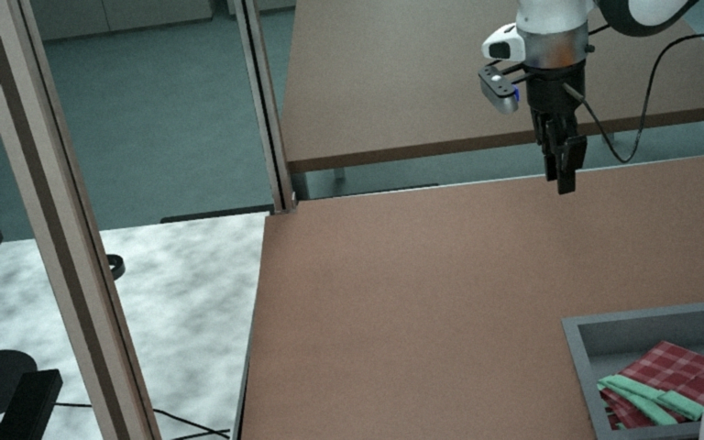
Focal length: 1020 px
Q1. From the spot at pixel (628, 390), how far is the spot at pixel (581, 266)? Answer in meters. Leave out the unit.
A1. 0.42

Q2. what's the real distance the spot at pixel (392, 220) to the spot at pixel (9, 39)
Answer in meters. Leave out the unit.
A2. 1.39

Q3. Depth-wise, the spot at pixel (294, 50) or the spot at pixel (656, 313): which comes first?
A3. spot at pixel (656, 313)

Q4. Camera-to-spot at pixel (283, 210) range? Answer in meters. Leave out the unit.
A4. 2.18

Q5. Depth of the spot at pixel (9, 39) from the viewer? Answer in meters. Leave out the unit.
A5. 0.74

